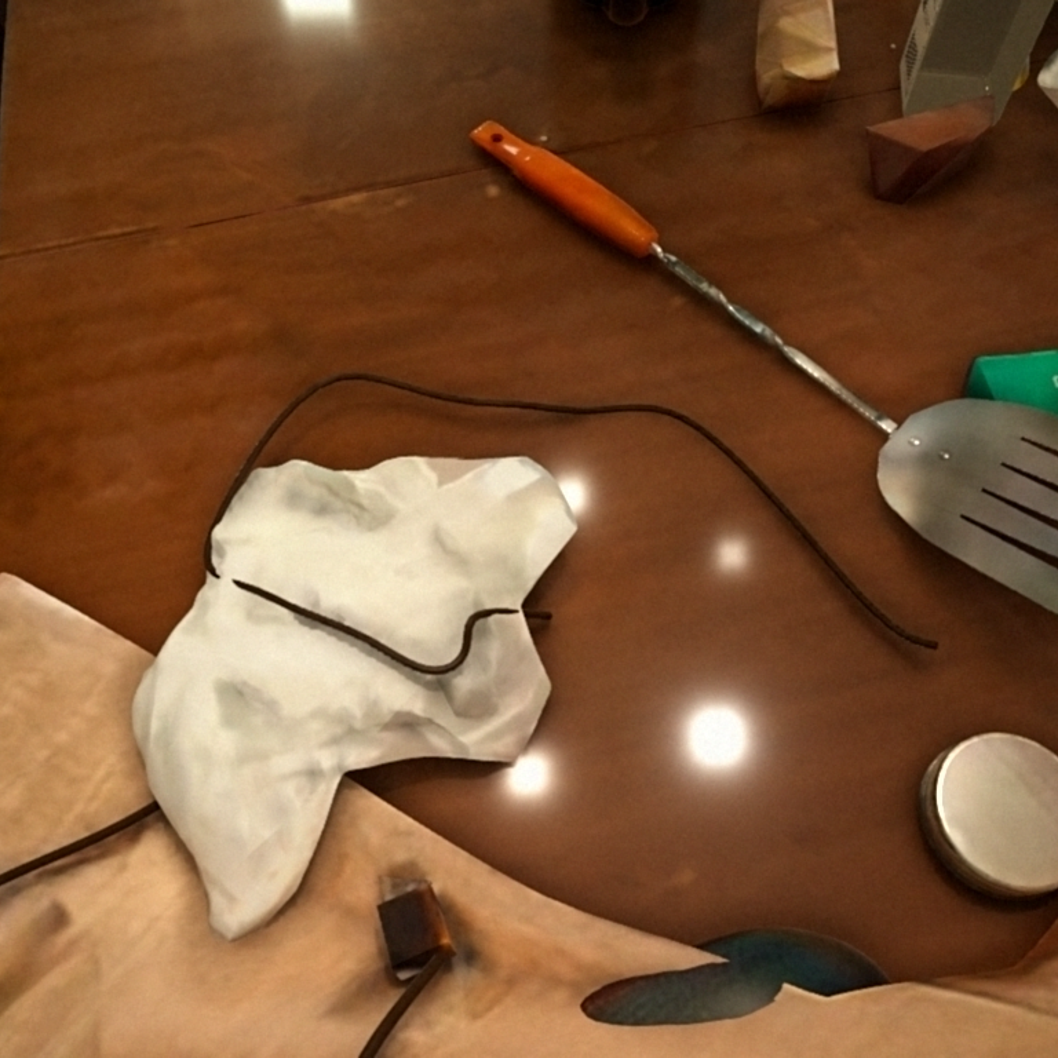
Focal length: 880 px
Planning a pinch grasp on the brown block located at (900, 143): how wide is it? Report lengths in millimeters.
29 millimetres
What is the true length of the brown block located at (900, 143), not its size in pixels?
a) 10 millimetres b) 47 millimetres c) 4 millimetres d) 21 millimetres
b)
Determine the distance from the white cloth located at (237, 799) to the light wooden block located at (807, 35).
a) 617 millimetres b) 1645 millimetres c) 1007 millimetres d) 378 millimetres
d)
At what distance from the camera does the slotted metal spatula located at (920, 458) appear?
a) 190 millimetres b) 304 millimetres
b)
which one is more distant the brown block located at (900, 143) or the dark computer mouse located at (825, 976)
a) the dark computer mouse b) the brown block
b)
